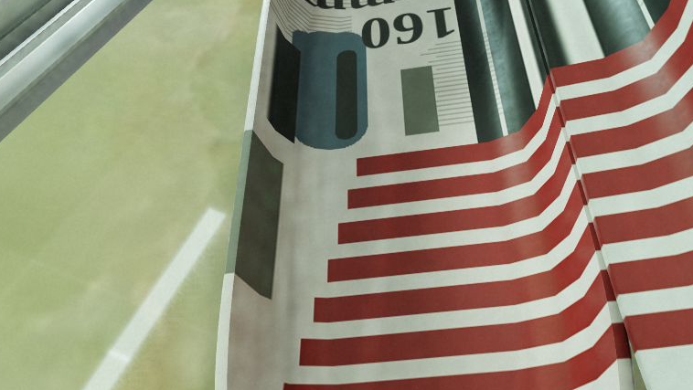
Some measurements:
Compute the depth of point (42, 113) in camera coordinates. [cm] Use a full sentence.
The camera is separated from point (42, 113) by 15.4 cm.
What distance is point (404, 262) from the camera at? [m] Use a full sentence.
From the viewpoint of this photo, point (404, 262) is 0.110 m away.
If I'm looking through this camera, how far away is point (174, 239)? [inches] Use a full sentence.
From where the picture was taken, point (174, 239) is about 5.3 in away.
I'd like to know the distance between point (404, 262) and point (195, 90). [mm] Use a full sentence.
Between point (404, 262) and point (195, 90), the distance is 86 mm.
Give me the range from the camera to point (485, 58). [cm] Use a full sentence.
From where the picture was taken, point (485, 58) is about 13.5 cm away.
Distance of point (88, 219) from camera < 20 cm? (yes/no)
yes
